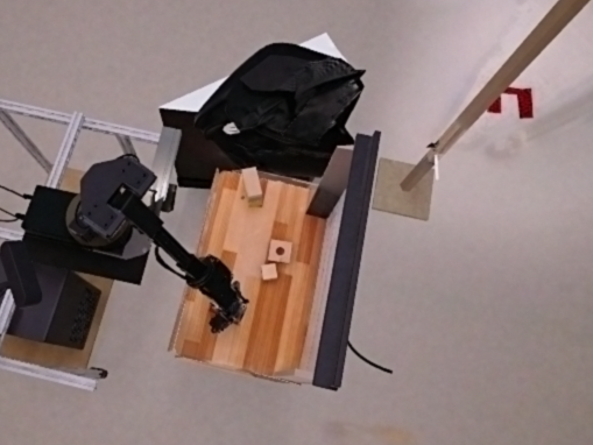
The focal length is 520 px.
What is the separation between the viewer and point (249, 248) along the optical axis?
1076mm

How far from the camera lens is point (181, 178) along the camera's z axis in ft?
5.245

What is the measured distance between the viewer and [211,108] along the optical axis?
115.2 cm

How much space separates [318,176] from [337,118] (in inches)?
11.74

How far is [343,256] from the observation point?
715mm

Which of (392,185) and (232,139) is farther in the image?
(392,185)

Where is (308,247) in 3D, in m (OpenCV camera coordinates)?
(0.024, 0.052, 1.092)

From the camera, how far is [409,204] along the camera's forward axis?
1.713 m

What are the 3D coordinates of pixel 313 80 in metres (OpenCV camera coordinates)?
(0.040, -0.324, 1.192)

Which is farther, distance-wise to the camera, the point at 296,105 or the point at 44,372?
the point at 296,105

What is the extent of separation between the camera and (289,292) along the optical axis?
1060 mm

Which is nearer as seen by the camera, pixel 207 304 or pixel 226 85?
pixel 207 304

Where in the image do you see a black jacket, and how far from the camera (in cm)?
[244, 118], 115.7 cm

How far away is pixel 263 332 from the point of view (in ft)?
3.387

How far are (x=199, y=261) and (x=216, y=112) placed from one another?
1.670 feet

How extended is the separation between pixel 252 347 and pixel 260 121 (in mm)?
482

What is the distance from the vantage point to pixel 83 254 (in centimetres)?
99.0

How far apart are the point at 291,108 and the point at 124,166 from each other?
607 mm
